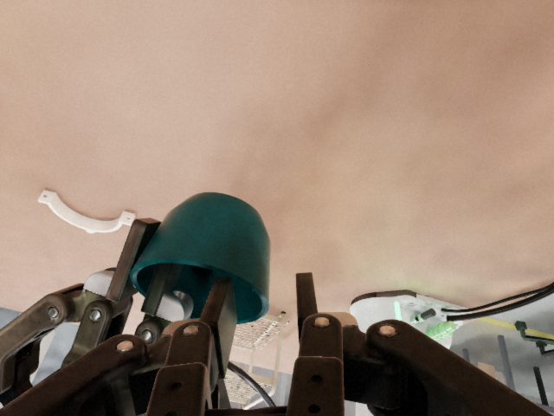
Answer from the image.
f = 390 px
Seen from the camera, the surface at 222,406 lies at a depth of 18.0 cm.
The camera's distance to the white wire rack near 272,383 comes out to 81.3 cm.
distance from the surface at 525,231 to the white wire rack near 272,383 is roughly 55.7 cm
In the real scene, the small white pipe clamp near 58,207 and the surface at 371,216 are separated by 51.0 cm, point to point.
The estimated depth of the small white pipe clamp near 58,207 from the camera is 64.7 cm.
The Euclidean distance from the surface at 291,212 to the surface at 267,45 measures 27.3 cm.
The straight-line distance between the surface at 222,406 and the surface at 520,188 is 46.8 cm.
